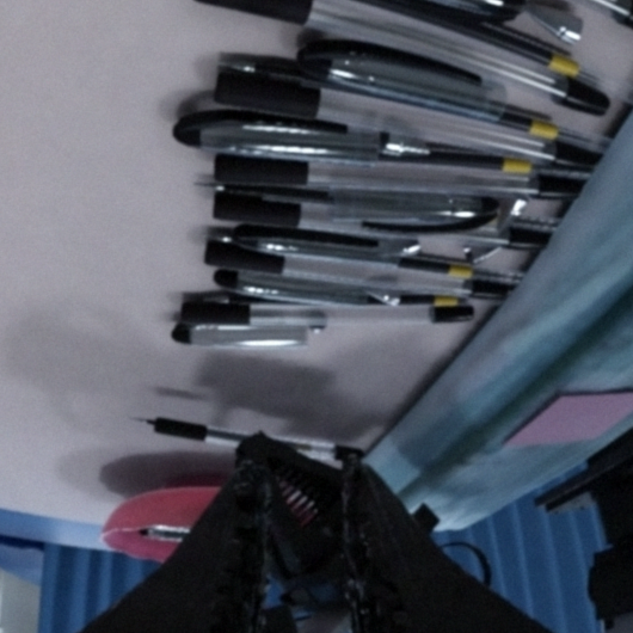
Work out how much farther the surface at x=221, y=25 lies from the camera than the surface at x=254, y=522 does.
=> 5.5 centimetres
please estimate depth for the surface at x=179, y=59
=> 13.9 centimetres
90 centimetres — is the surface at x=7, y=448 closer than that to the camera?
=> Yes
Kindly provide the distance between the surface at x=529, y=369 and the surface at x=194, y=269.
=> 15.5 centimetres
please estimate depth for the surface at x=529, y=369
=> 24.7 centimetres
